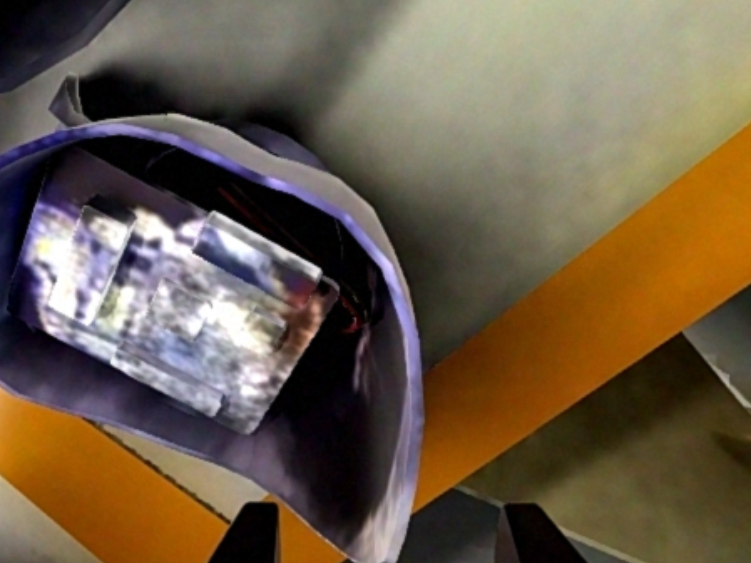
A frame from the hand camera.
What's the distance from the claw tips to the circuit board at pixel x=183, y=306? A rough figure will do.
About 0.07 m
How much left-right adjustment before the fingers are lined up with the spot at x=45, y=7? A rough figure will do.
0.05 m to the left
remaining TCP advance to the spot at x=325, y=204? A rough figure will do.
About 0.05 m
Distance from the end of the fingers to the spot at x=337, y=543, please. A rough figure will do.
About 0.06 m
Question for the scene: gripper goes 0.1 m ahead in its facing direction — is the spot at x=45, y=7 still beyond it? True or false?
False
